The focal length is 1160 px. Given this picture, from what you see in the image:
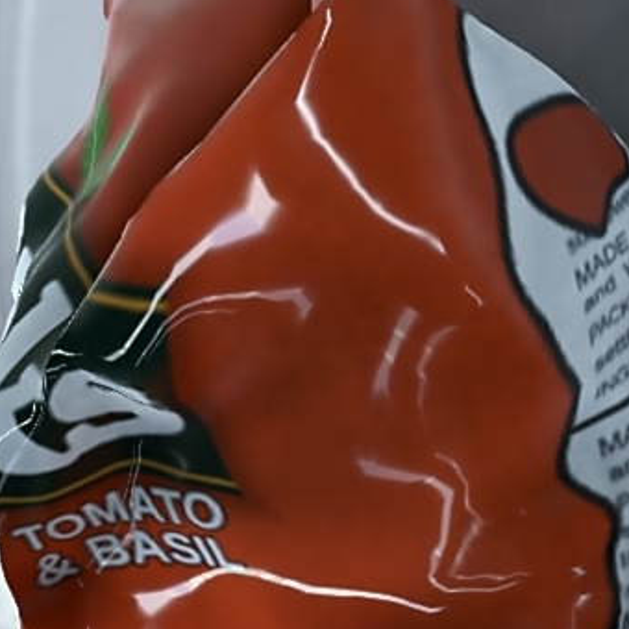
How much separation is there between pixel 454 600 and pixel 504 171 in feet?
0.141

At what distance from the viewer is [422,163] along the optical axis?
94 mm

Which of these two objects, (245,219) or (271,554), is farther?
(271,554)

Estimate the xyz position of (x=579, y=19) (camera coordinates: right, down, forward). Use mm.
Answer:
(31, -35, 140)

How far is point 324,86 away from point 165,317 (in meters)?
0.024

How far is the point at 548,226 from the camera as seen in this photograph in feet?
0.328

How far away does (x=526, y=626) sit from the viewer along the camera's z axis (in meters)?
0.111

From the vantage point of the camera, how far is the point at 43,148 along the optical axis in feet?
0.823

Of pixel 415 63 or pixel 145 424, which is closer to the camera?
pixel 415 63

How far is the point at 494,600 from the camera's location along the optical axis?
112 mm

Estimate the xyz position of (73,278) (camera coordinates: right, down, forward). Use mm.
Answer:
(-25, -4, 118)

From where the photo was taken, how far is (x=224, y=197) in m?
0.095

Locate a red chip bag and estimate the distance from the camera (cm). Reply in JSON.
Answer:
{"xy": [330, 607], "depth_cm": 11.9}

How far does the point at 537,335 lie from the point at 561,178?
0.047 feet

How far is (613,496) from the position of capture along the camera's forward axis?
109mm

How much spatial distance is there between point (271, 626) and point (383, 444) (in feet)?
0.097

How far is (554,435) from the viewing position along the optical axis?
0.106 metres
